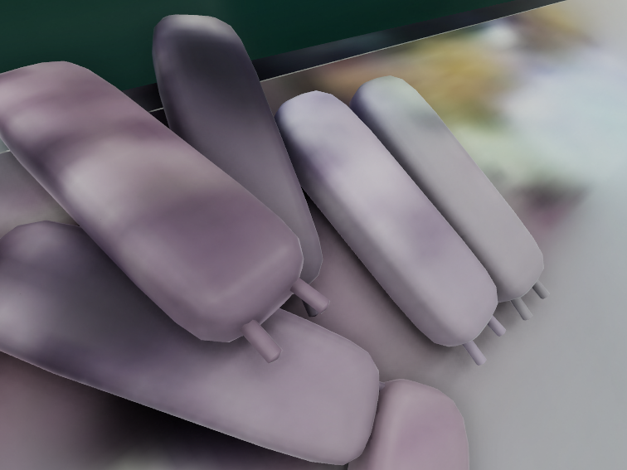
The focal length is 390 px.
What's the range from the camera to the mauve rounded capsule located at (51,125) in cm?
8.6 centimetres or so.
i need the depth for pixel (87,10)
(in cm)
Pixel (87,10) sits about 15.0 centimetres away.
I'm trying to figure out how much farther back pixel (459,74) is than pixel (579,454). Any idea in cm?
About 5.7 centimetres further away.
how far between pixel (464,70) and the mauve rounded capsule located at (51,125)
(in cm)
Best guess: 18.1 centimetres.
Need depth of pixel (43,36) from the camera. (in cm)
Estimated at 14.0 centimetres.
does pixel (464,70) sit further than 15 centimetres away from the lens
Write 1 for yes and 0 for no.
1
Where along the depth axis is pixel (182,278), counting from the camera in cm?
That's 6.8 centimetres.
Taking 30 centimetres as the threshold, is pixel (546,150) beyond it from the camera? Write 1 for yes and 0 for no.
0
